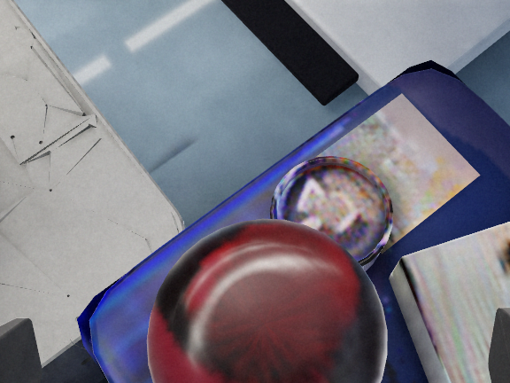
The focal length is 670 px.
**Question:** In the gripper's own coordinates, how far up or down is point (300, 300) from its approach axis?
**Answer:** Down: 2.3 centimeters

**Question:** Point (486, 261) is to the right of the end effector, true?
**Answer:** Yep

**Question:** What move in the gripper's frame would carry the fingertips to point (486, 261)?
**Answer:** Right: 10.6 centimeters; down: 10.2 centimeters; forward: 18.8 centimeters

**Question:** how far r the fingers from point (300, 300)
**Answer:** About 5.0 centimeters

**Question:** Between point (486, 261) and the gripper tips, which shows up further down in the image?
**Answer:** The gripper tips

